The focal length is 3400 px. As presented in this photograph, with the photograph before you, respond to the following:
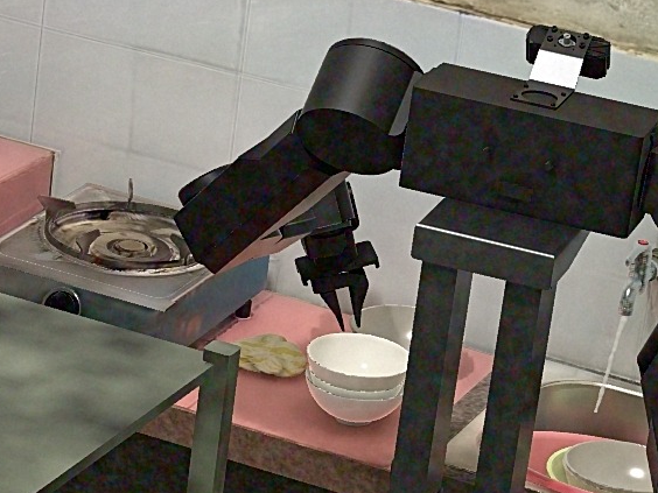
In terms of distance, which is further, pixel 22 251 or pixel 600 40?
pixel 22 251

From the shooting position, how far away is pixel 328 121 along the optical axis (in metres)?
3.722

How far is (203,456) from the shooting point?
266.1 cm

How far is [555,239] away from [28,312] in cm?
105.2

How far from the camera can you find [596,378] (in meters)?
4.446

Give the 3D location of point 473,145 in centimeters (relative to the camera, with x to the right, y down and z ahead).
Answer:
(15.6, -11.0, 367.0)

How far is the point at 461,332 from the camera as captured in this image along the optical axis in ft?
12.168

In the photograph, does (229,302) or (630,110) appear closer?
(630,110)

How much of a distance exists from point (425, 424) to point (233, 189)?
0.423m

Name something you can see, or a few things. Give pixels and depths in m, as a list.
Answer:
- white bowl (347, 364): 4.312 m
- silver tap (643, 273): 4.301 m
- yellowish white dish cloth (282, 353): 4.386 m

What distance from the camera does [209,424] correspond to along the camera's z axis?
104.37 inches

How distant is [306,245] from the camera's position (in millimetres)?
4346

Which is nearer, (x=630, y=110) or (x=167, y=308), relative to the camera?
(x=630, y=110)

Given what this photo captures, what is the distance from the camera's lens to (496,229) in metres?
3.626

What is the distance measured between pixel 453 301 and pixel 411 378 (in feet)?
0.342

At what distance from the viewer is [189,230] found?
13.314 feet

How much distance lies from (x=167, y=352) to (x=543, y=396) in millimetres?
1827

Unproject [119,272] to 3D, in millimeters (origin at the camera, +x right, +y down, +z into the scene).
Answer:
(-273, 34, 4432)
